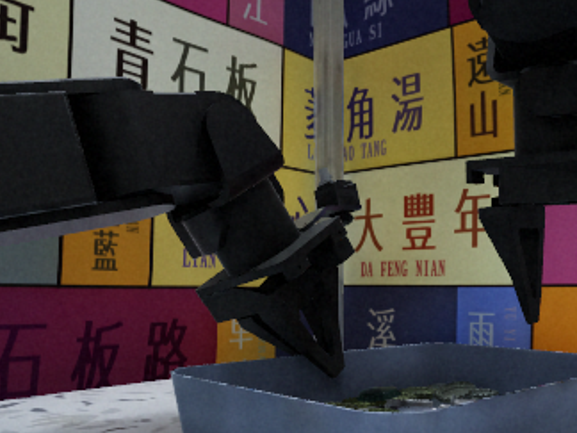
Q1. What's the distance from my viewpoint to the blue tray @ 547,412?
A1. 300 mm

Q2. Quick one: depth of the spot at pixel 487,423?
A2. 264 mm

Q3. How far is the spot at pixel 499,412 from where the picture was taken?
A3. 270 mm

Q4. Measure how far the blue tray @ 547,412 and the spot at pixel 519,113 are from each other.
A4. 173 mm

